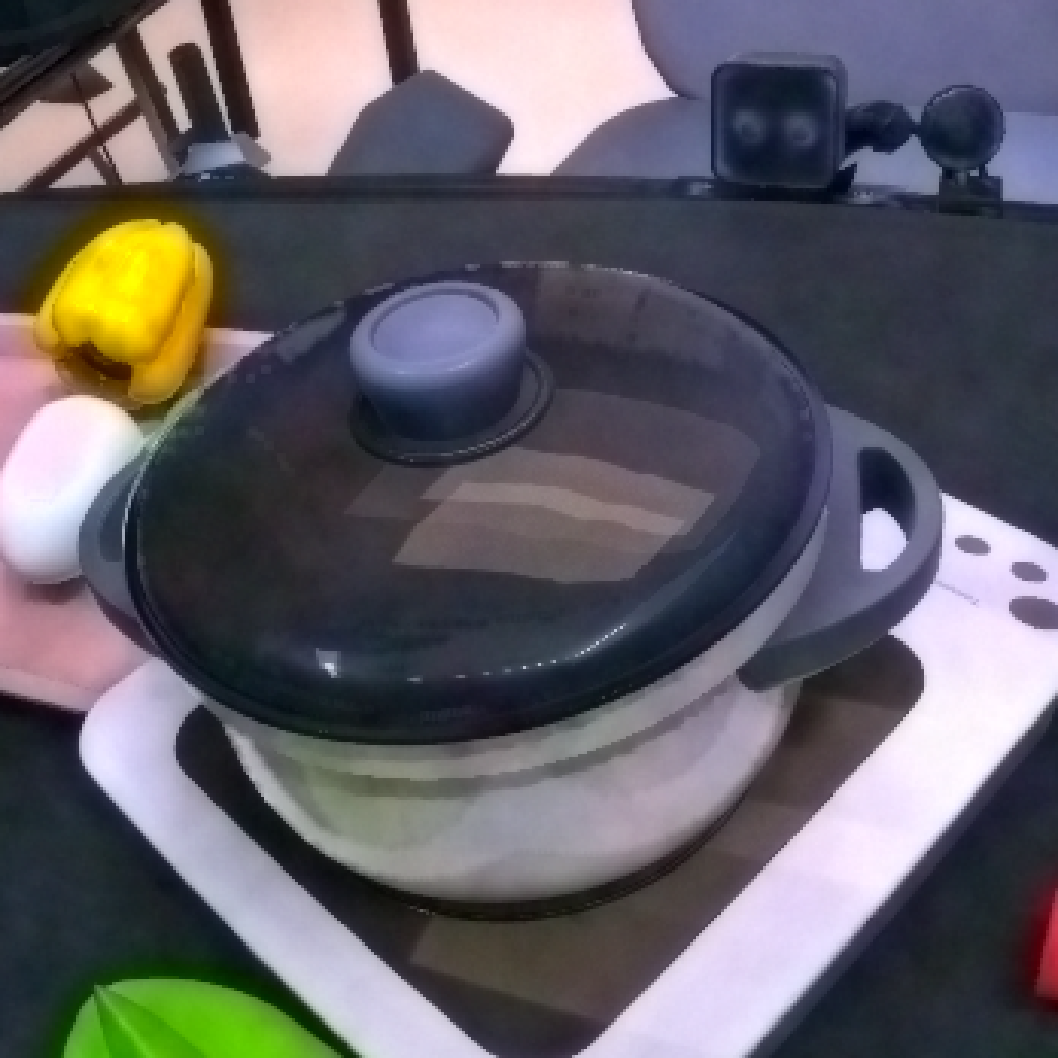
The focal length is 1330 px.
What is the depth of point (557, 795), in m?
0.188
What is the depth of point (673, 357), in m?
0.212
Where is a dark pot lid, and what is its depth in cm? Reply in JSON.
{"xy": [393, 515], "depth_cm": 18.4}
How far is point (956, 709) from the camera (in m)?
0.245
